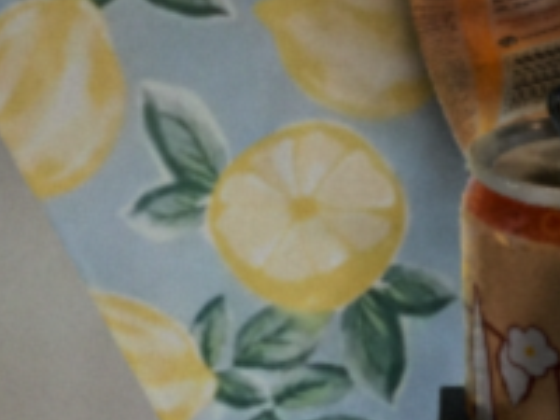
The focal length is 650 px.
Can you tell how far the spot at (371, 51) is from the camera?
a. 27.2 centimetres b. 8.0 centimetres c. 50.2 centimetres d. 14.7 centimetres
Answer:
a.
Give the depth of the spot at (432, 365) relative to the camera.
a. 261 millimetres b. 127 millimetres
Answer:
a.
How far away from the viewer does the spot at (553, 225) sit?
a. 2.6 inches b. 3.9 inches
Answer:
b.
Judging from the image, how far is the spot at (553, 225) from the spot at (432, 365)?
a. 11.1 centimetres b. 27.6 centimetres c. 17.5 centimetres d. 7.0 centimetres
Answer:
c.
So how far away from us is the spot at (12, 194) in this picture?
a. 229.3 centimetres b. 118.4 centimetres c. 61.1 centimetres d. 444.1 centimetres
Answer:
b.
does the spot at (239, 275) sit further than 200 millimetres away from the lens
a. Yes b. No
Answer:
a.
